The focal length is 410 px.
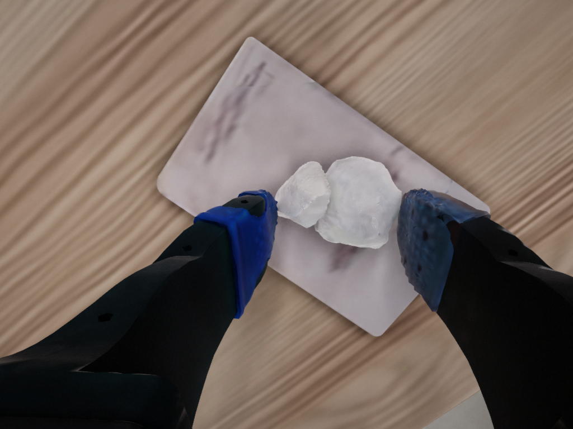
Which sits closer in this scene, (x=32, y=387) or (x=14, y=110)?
(x=32, y=387)

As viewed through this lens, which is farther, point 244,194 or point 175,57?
point 175,57

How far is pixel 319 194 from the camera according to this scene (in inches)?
4.38

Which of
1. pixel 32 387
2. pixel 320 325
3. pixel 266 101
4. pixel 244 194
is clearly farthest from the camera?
pixel 320 325

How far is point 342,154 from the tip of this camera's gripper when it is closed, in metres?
0.019

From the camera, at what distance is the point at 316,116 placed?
0.443ft

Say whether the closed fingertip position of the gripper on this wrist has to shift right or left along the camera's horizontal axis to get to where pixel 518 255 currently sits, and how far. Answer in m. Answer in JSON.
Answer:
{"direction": "right", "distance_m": 0.031}

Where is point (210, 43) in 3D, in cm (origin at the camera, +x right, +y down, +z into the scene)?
(-2.6, -5.8, 13.8)

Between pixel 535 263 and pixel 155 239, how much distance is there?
0.125 meters

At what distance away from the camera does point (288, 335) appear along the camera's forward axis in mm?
162

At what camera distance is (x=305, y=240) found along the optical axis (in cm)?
14.5

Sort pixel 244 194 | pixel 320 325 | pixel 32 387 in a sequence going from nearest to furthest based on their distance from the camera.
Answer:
1. pixel 32 387
2. pixel 244 194
3. pixel 320 325

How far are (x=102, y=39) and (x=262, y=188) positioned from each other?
75mm

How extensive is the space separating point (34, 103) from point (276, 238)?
100mm

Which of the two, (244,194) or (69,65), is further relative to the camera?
(69,65)

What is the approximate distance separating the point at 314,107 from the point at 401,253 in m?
0.055

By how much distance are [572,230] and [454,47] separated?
0.250 feet

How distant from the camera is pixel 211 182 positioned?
143 mm

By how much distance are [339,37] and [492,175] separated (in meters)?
0.071

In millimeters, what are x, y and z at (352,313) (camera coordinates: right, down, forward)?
(24, 37, 151)

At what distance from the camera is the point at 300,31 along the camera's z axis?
13.5 cm

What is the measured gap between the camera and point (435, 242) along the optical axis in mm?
98

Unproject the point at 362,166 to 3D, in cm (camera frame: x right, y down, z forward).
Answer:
(2.2, -1.4, 11.9)

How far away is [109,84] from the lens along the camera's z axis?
0.144 metres

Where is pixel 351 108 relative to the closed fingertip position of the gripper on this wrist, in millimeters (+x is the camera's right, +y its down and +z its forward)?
(6, -29, 9)

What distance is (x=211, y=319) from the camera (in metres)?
0.094

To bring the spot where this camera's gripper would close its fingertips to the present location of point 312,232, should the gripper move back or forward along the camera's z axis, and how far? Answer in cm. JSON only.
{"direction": "forward", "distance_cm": 1.9}
